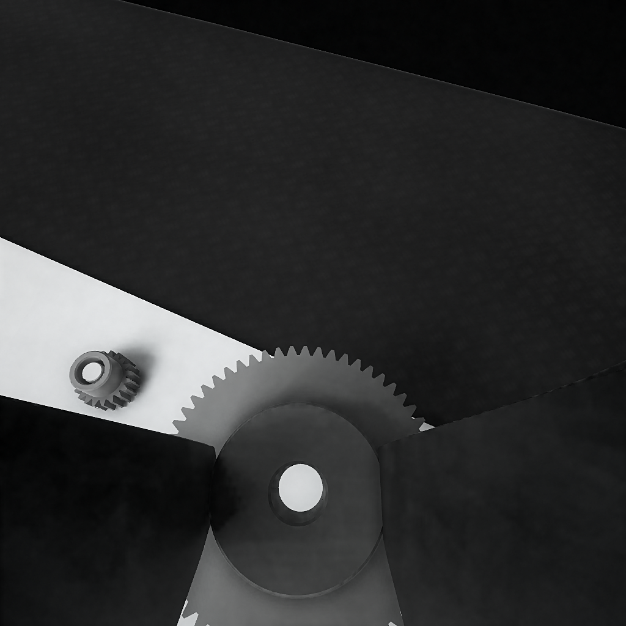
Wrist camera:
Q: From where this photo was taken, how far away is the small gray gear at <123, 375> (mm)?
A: 162
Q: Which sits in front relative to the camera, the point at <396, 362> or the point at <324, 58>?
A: point at <396, 362>
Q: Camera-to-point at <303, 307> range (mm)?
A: 192
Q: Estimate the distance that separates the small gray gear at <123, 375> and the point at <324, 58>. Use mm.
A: 232
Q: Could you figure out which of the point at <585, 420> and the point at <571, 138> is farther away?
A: point at <571, 138>
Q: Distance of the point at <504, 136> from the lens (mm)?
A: 238
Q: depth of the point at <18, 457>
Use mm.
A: 29
